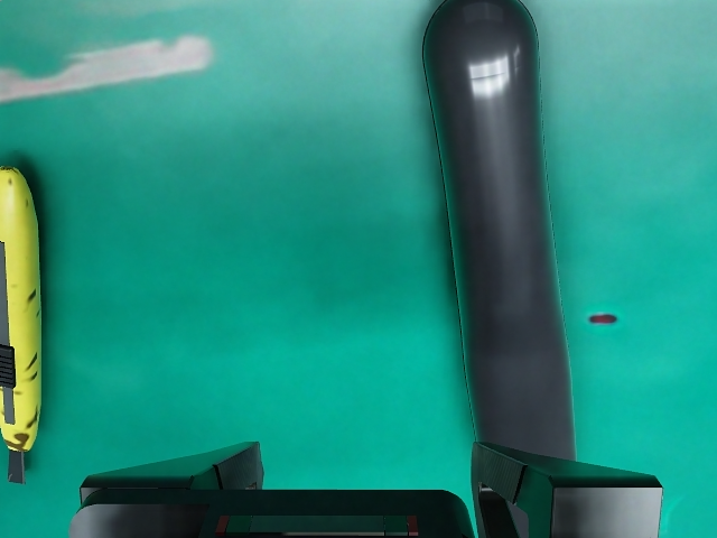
Input: Does the surface at (134, 492) appear deeper in the image than the surface at (380, 144)? Yes or no?
Output: No
Input: Need the farther of the surface at (90, 113) and the surface at (683, 525) from the camera.
Output: The surface at (683, 525)
Input: What's the range from the camera to the black handle at (482, 144)?
Output: 0.212 metres
Input: What distance separates the surface at (52, 145) from the camera?
Output: 0.239 metres
Input: how far away is the surface at (646, 138) from the camera in this shot
Output: 0.228 metres
Input: How far into the scene is the surface at (359, 45), counting from the camera?
Output: 0.216 metres
